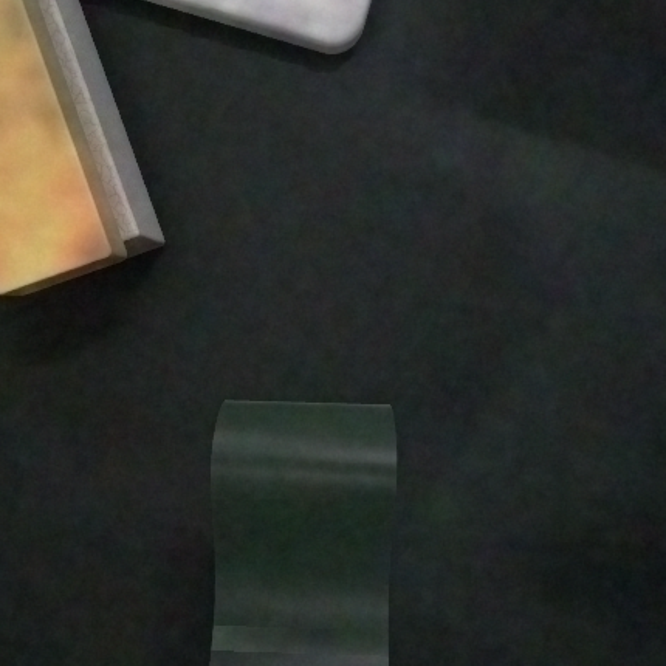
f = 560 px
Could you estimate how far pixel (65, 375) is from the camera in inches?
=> 5.8
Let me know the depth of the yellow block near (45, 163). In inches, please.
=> 4.4
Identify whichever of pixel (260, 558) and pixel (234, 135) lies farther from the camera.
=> pixel (234, 135)
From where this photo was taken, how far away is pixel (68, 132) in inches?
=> 4.4
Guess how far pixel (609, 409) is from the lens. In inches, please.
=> 5.9
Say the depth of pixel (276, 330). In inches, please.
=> 5.8
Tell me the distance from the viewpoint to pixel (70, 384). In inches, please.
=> 5.8
